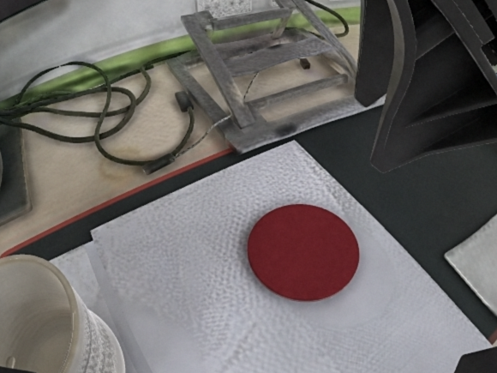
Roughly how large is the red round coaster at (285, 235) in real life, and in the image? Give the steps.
True size ≈ 8.5 cm
Edges: (247, 252), (359, 252)
Size in pixels = 359 - 247 = 112 px
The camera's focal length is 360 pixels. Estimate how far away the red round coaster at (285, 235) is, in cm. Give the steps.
Distance = focal length × true size / size in pixels = 360 × 8.5 / 112 = 27.3 cm
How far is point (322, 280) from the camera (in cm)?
24.6
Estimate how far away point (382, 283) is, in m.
0.251
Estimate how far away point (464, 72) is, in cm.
11.8
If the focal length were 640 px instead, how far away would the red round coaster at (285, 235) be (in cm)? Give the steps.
Distance = focal length × true size / size in pixels = 640 × 8.5 / 112 = 48.6 cm
